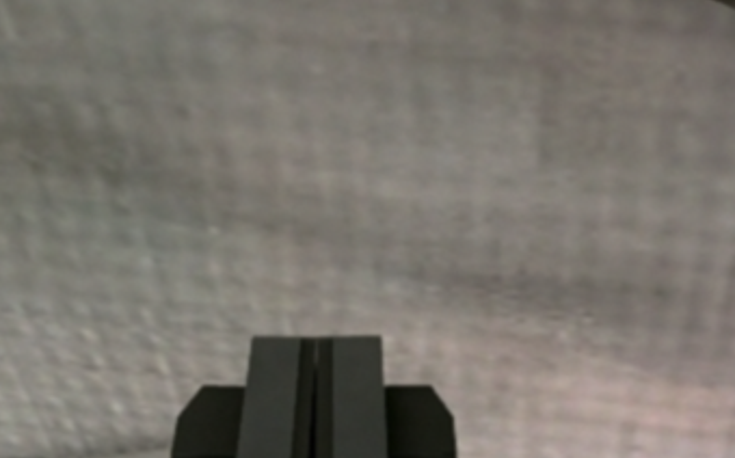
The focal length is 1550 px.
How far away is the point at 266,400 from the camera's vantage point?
150mm

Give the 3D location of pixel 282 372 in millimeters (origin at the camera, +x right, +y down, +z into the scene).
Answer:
(-8, 14, 154)

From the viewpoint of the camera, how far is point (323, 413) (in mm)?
148

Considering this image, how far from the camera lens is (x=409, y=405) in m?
0.156

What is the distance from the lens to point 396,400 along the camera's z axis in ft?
0.513

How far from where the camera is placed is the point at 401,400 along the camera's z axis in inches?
6.15

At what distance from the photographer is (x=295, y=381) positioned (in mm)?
153

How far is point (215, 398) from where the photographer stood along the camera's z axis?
156 mm

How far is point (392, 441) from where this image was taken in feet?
0.496

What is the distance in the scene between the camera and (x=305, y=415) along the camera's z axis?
0.148 meters
